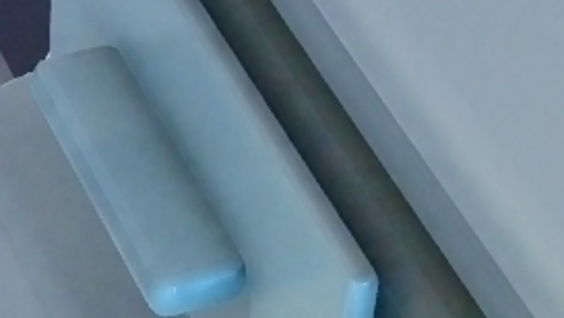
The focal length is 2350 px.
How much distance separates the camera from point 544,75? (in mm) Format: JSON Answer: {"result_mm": 265}
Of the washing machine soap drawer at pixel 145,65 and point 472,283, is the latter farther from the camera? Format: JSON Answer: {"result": false}
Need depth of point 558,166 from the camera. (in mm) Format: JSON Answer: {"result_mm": 254}
